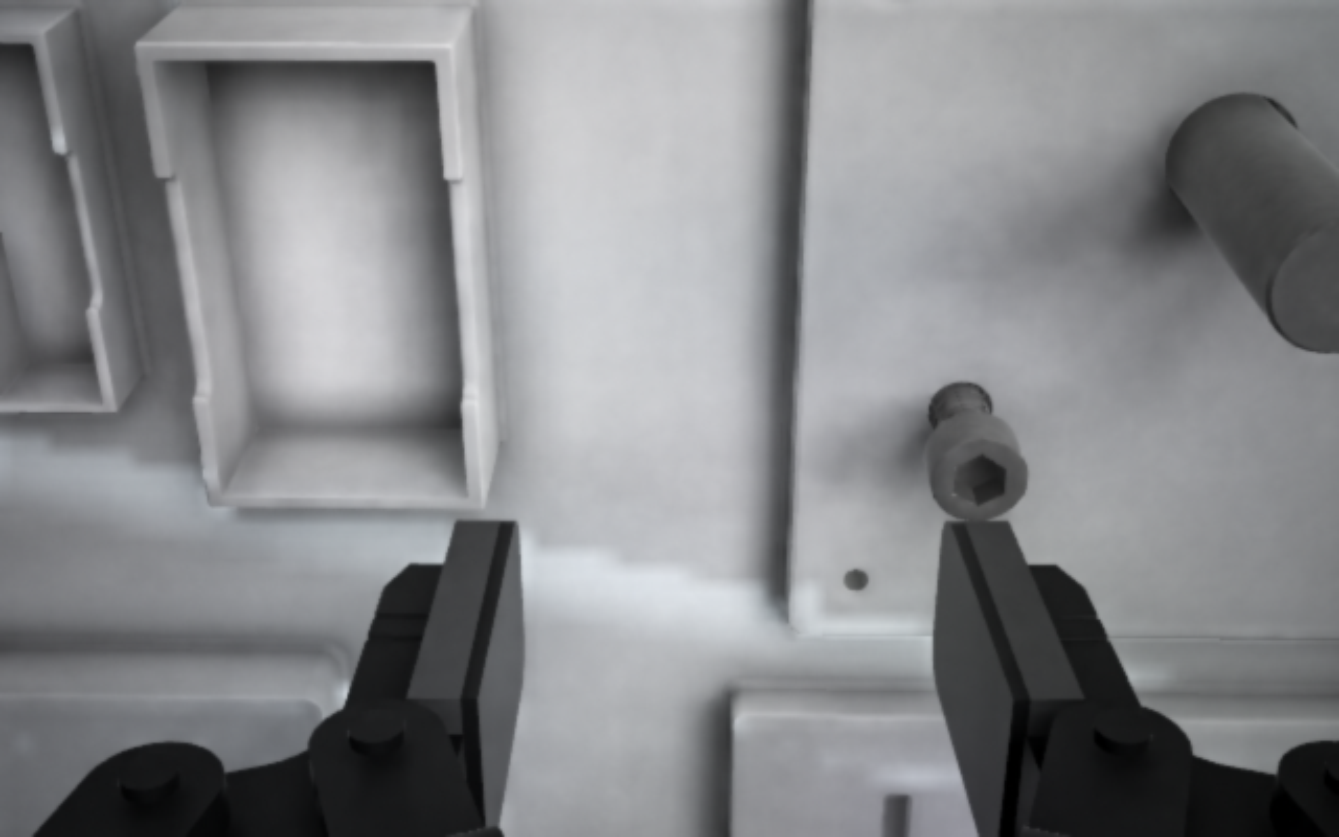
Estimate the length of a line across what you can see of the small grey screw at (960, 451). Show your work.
Actual size: about 1.3 cm
Edges: (924, 451), (1023, 451)
Apparent size = 1023 - 924 = 99 px
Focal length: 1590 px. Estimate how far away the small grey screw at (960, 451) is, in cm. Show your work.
Distance from the camera = focal length * actual size / apparent size = 1590 * 1.3 / 99 = 20.9 cm
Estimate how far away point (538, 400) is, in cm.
23.6
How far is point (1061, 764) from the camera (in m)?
0.136
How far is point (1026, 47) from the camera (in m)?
0.201
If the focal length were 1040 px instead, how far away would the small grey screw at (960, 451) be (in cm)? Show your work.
Distance from the camera = focal length * actual size / apparent size = 1040 * 1.3 / 99 = 13.7 cm
